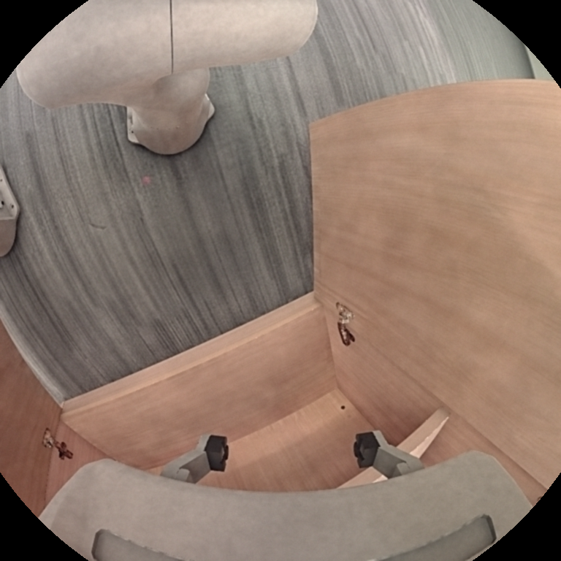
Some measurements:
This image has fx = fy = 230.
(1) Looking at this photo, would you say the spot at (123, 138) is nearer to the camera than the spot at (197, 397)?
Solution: Yes.
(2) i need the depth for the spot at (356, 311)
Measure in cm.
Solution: 46.4 cm.
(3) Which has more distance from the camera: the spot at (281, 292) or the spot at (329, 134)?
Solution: The spot at (281, 292).
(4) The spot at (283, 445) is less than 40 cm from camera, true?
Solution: No.
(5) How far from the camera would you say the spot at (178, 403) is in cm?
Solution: 52.8 cm.
